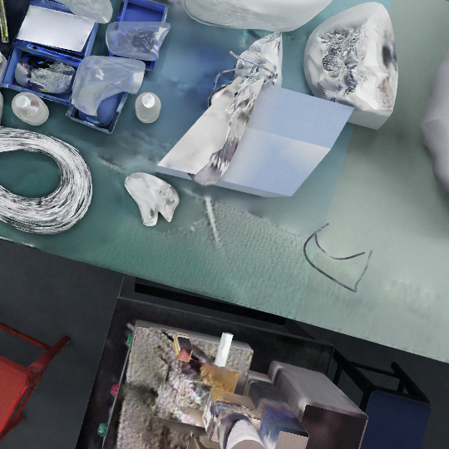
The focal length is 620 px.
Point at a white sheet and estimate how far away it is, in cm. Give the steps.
Position in the image: (46, 19)
Endpoints: (23, 21), (87, 36)
Apparent size = √((87 - 23)² + (36 - 21)²) = 66 px
Real size ≈ 17.3 cm
Depth = focal length · real size / apparent size = 620 · 17.3 / 66 = 162.5 cm
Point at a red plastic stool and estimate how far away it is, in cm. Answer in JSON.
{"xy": [0, 399], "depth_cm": 189.5}
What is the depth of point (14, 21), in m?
1.671
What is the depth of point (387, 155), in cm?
193.6
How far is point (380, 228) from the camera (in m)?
1.920
